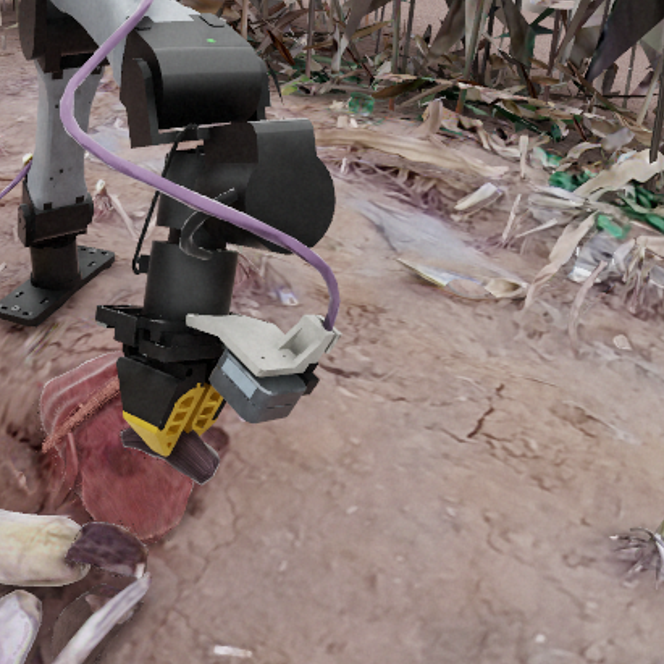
The point at [572, 567] closer than the purple streaked corn ear located at [2, 658]?
Options: Yes | No

No

The point at [18, 159] closer than the point at [508, 441]?
Options: Yes | No

No

The point at [136, 525] closer than the point at [556, 323]?
Options: No | Yes

Yes

